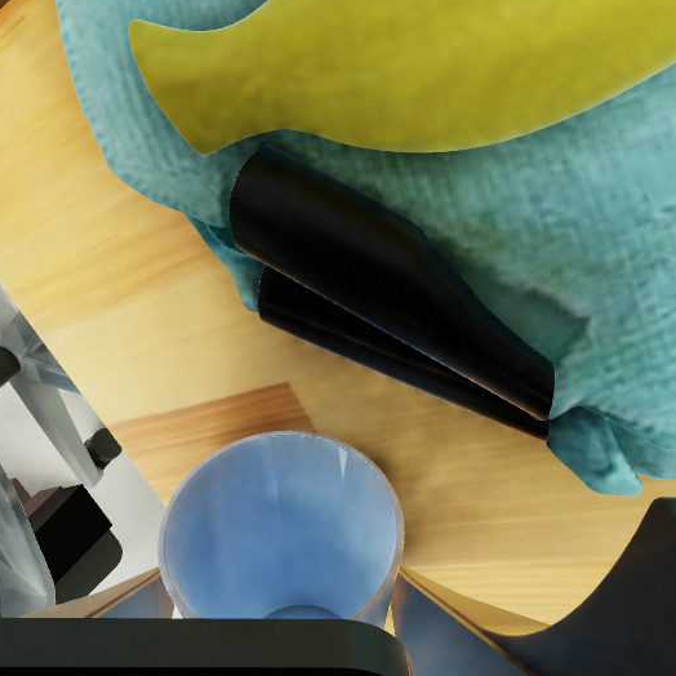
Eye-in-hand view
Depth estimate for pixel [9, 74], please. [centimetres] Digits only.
12.3
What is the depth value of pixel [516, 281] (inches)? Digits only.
3.4
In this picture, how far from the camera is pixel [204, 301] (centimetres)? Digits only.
13.9
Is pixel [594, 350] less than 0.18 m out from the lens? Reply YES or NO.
YES.
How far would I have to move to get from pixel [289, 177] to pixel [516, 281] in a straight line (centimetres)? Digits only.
3.3
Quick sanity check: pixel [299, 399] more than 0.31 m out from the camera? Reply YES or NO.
NO.
